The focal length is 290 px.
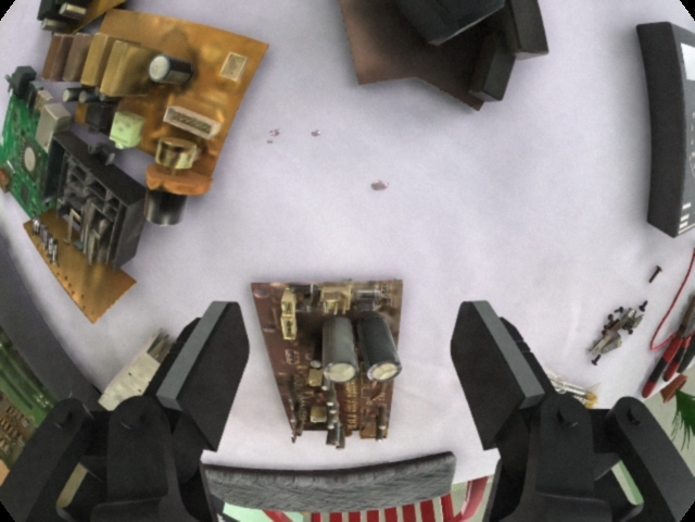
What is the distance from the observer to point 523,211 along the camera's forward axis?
0.127 m

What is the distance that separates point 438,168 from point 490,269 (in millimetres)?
62

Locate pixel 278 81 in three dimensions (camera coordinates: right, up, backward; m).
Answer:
(-0.028, 0.074, -0.102)

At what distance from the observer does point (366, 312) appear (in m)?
0.150

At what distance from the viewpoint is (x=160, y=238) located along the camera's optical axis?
0.135m

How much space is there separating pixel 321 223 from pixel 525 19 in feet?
0.403

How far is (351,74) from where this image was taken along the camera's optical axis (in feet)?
0.332

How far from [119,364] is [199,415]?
226 millimetres

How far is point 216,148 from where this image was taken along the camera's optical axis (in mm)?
111

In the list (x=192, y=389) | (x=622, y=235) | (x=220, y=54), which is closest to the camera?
(x=192, y=389)

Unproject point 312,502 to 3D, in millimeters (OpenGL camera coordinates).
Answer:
(-44, -302, -274)

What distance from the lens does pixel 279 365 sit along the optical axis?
170mm

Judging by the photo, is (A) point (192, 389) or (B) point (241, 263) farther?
(B) point (241, 263)

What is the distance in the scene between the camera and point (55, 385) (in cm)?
15.0

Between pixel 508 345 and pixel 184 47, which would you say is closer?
pixel 508 345

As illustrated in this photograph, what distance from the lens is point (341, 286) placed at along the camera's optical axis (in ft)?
0.467

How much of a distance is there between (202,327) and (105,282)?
119 millimetres
